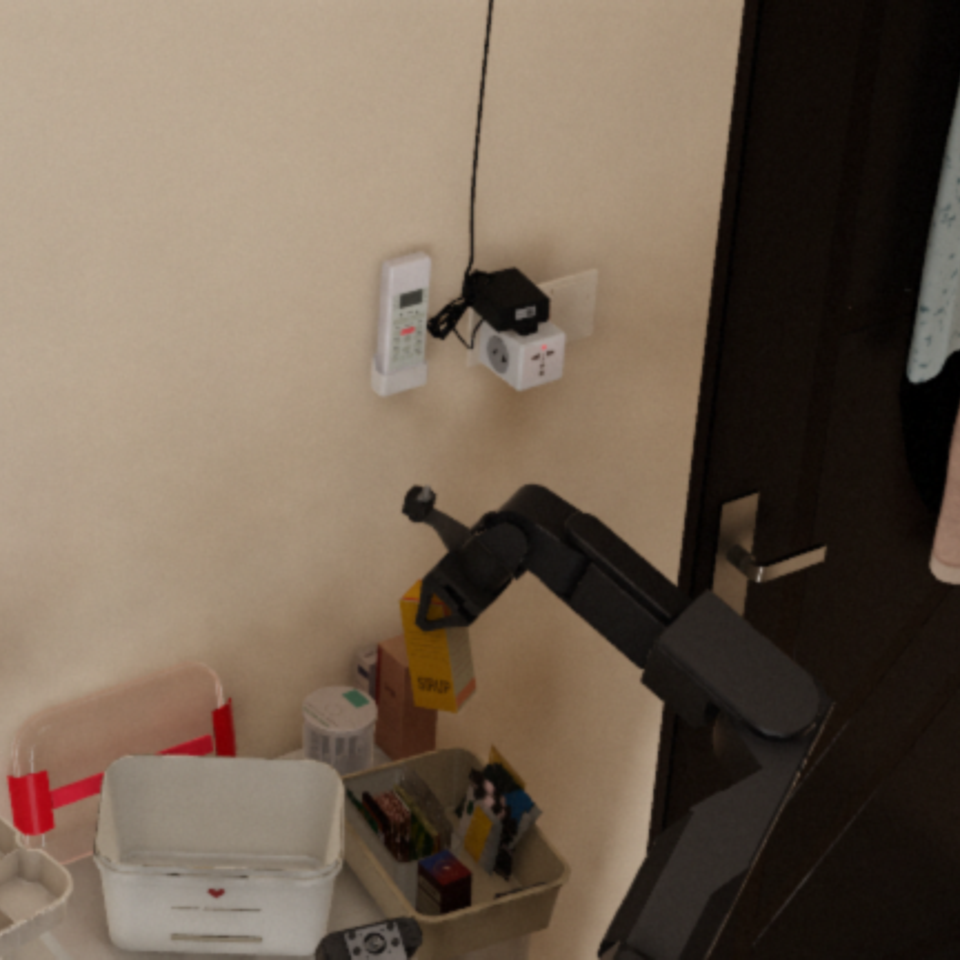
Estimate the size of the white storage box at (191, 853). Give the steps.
Real size ≈ 25.0 cm
Edge pixels: (93, 850), (341, 858)
Size in pixels = sqrt((341 - 93)^2 + (858 - 850)^2) = 248 px
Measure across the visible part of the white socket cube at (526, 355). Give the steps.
Real size ≈ 9.1 cm
Edge pixels: (480, 357), (564, 354)
Size in pixels = sqrt((564 - 480)^2 + (357 - 354)^2) = 84 px
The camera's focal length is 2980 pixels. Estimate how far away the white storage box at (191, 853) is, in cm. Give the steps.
Distance from the camera = focal length * real size / size in pixels = 2980 * 25.0 / 248 = 300.4 cm
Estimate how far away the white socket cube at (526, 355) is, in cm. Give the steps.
Distance from the camera = focal length * real size / size in pixels = 2980 * 9.1 / 84 = 322.8 cm
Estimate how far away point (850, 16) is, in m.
3.232
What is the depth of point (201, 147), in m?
2.823
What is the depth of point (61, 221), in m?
2.774
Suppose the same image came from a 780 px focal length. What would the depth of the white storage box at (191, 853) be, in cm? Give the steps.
Distance from the camera = focal length * real size / size in pixels = 780 * 25.0 / 248 = 78.6 cm
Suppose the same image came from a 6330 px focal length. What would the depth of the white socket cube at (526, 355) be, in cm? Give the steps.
Distance from the camera = focal length * real size / size in pixels = 6330 * 9.1 / 84 = 685.8 cm
